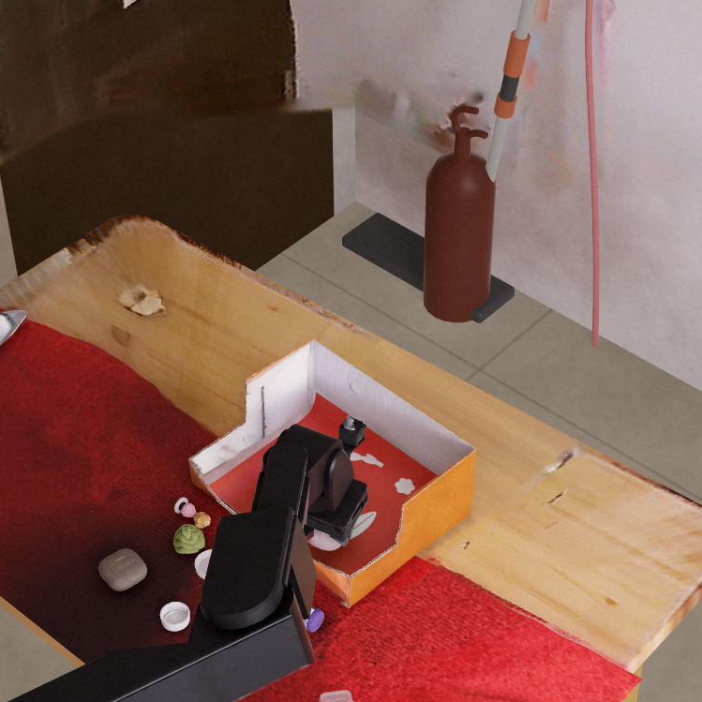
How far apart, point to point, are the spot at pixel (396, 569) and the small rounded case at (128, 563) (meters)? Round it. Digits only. 0.3
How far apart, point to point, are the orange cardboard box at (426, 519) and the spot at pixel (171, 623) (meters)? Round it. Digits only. 0.3
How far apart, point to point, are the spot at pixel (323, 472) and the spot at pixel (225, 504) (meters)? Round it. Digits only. 0.2
